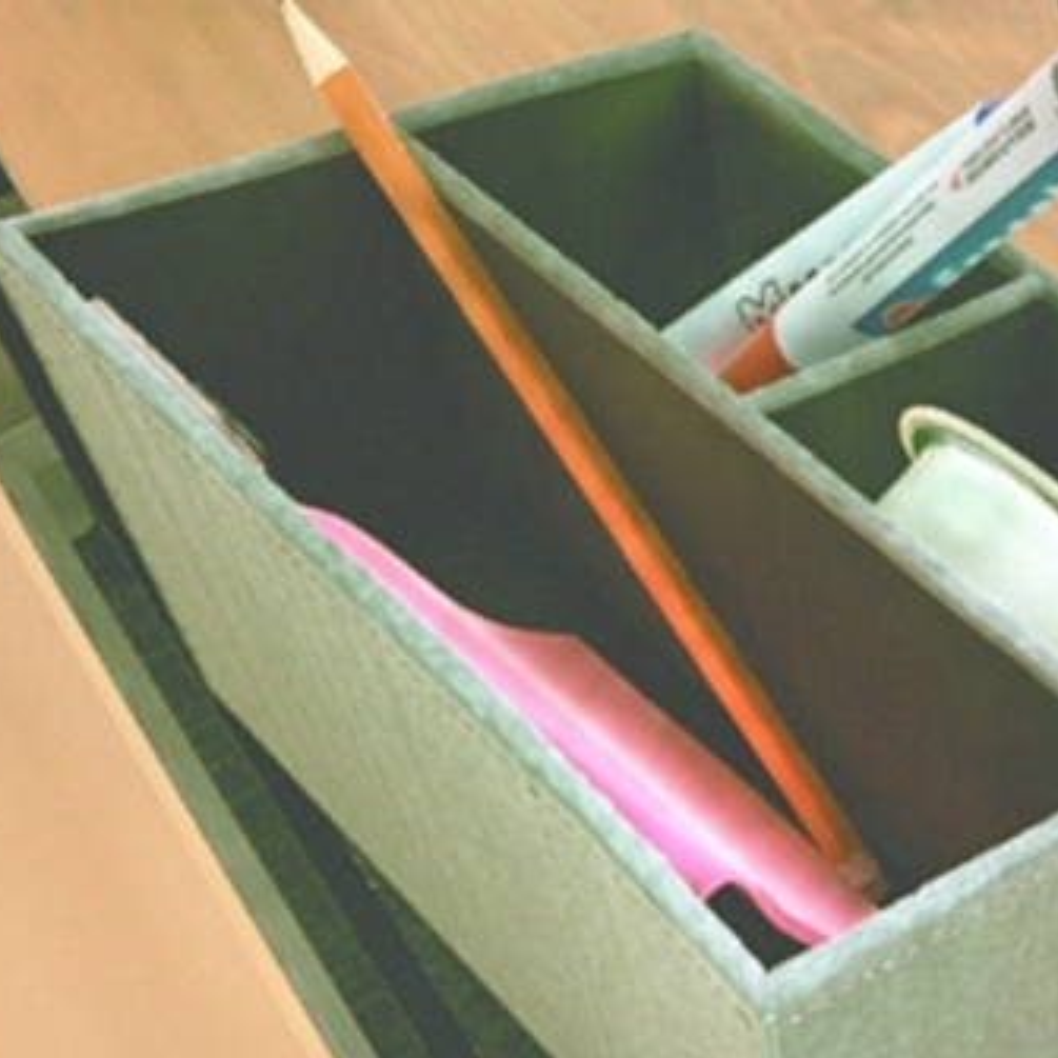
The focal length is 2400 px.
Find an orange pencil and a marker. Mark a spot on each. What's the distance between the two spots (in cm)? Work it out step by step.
Orange pencil: pixel (506, 342), depth ≈ 40.0 cm
Marker: pixel (926, 228), depth ≈ 37.6 cm
Gap across the image ≈ 6.8 cm
Depth gap = 40.0 − 37.6 = 2.4 cm
Distance = √(gap across the image² + depth gap²) = √(6.8² + 2.4²) = 7.2 cm
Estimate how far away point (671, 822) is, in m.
0.33
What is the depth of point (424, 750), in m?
0.34
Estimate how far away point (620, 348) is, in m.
0.38
